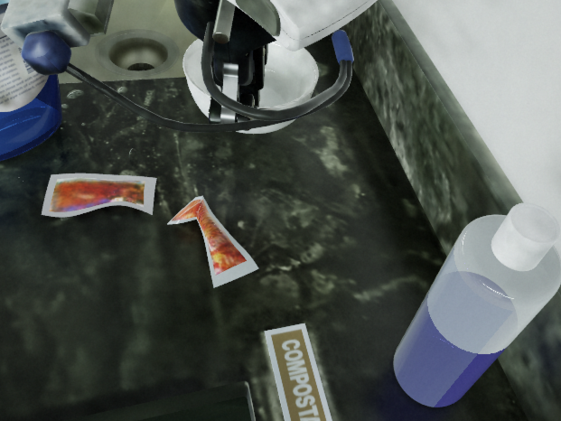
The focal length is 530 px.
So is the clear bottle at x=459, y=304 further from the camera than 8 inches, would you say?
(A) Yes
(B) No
A

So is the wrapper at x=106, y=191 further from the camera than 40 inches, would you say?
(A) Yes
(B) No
B

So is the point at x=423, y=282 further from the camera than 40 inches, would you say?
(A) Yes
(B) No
B

